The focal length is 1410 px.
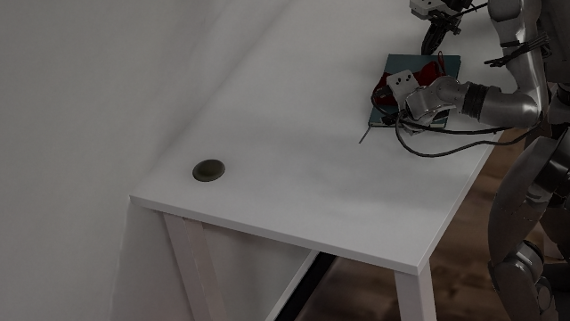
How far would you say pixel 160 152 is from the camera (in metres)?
2.770

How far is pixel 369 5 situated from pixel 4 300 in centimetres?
108.1

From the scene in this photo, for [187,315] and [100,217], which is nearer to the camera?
[100,217]

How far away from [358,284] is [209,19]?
3.075 feet

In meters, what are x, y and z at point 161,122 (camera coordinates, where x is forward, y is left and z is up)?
(2.752, 0.241, 0.074)

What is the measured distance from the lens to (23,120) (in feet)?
7.787

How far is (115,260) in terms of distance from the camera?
2.702 metres

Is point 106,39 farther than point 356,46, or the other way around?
point 356,46

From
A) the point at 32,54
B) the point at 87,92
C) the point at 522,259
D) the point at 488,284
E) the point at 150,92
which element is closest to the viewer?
the point at 32,54

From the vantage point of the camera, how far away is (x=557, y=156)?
268.0cm

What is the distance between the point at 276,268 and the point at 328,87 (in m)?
0.618

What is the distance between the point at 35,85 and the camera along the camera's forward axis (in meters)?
2.382

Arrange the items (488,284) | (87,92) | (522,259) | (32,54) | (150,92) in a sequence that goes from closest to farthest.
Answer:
(32,54), (87,92), (150,92), (522,259), (488,284)

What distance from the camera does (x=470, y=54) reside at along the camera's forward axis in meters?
2.861

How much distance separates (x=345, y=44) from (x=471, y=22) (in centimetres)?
26.7

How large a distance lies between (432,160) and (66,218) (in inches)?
26.89

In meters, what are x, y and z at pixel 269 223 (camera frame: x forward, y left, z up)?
(2.575, 0.028, -0.115)

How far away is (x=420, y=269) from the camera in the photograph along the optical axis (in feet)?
8.036

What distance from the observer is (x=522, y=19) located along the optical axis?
7.986ft

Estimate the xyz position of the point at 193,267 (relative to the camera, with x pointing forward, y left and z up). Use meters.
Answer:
(2.846, 0.184, -0.216)

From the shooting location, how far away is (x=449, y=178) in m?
2.588

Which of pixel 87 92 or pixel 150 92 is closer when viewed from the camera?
pixel 87 92

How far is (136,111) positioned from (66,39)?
279 mm
